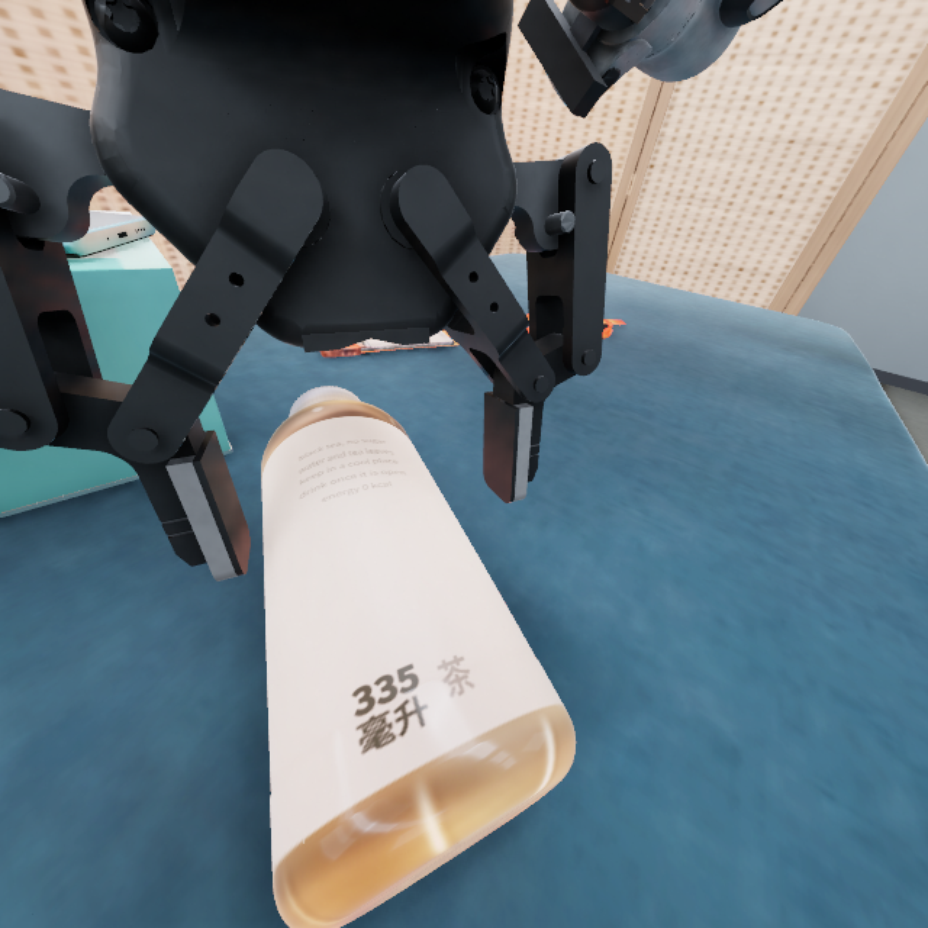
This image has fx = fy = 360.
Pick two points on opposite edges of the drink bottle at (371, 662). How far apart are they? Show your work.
Real size ≈ 6.1 cm
Edge pixels: (266, 665), (536, 658)
Apparent size = sqrt((536 - 266)^2 + (665 - 658)^2) = 270 px
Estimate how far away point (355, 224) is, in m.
0.078
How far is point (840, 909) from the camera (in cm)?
9.7
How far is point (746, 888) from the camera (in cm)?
9.9
